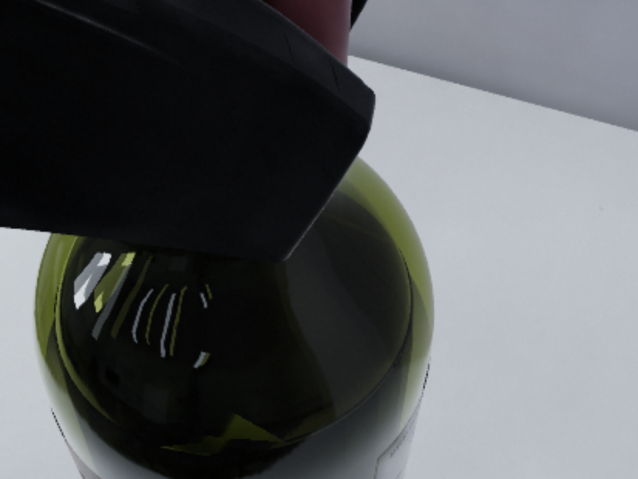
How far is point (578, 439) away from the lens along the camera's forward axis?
0.305m

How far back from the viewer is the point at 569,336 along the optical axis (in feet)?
1.107

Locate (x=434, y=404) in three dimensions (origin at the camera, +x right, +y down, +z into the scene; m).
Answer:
(0.049, 0.070, 0.317)

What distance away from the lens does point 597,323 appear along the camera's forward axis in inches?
13.43

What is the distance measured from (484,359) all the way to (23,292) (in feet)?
0.740

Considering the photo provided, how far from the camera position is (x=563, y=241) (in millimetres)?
374

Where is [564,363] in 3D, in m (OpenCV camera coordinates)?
(0.108, 0.055, 0.328)

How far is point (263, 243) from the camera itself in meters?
0.070

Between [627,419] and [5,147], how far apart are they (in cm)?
30.3

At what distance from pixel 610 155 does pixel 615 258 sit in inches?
3.03

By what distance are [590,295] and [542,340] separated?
0.037 m

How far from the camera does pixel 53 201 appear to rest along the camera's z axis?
0.219 ft

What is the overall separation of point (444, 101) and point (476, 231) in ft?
0.353

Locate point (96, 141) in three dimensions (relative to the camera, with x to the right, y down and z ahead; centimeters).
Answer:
(-1.9, -0.8, 6.1)

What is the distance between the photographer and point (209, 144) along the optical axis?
0.060 m

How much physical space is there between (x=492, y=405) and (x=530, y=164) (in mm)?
155

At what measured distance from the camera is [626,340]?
33.5 centimetres

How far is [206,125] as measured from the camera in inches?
2.31
